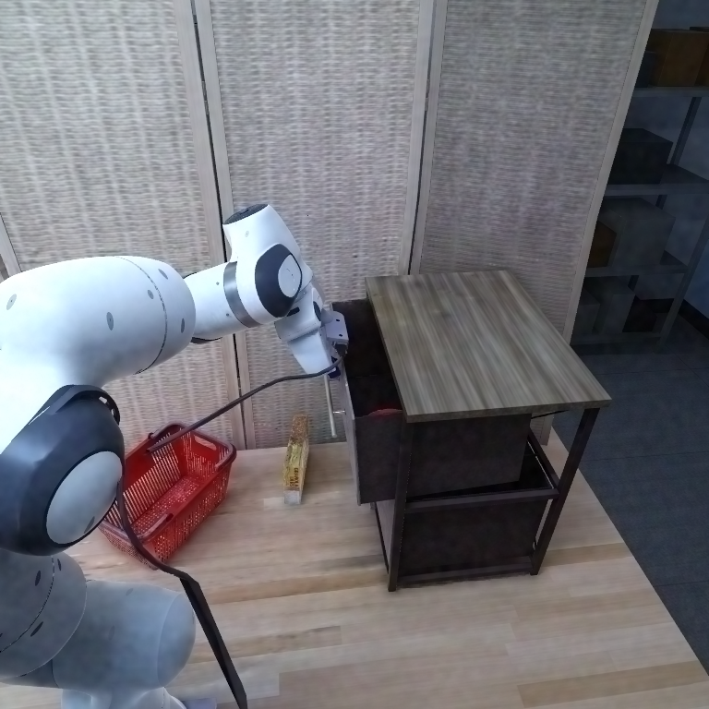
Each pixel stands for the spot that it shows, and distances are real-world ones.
spatial distance point (x=450, y=277) to point (x=674, y=506): 174.9 cm
point (x=674, y=506) observed depth: 219.1 cm
the brown drawer chest seen at (x=479, y=351) distance from lens: 87.2 cm
the red shopping basket seen at (x=136, y=462) depth (from camera): 113.6 cm
